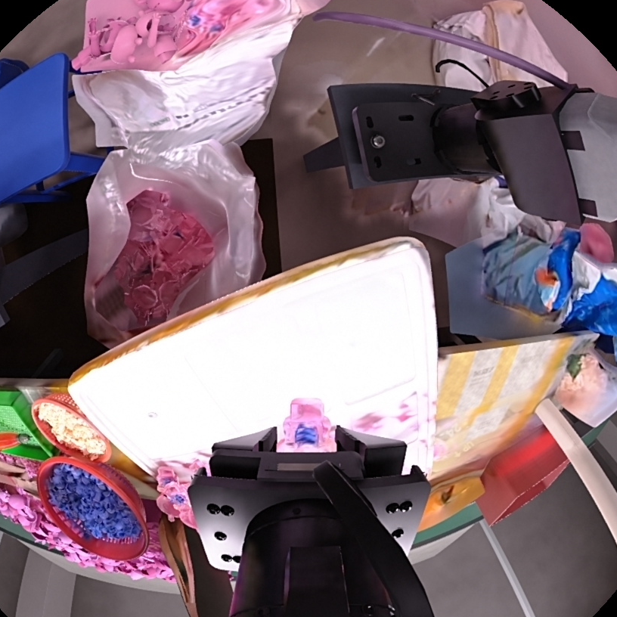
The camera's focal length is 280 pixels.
Estimate depth: the large red basket seen at [135, 552].
=> It's 28.7 cm away.
The white sack seen at [185, 79] to the blue stool seen at [50, 151], how far?
=> Looks like 35.8 cm.
Are the camera and the spot at [165, 449] separated by more than 67 cm?
=> no
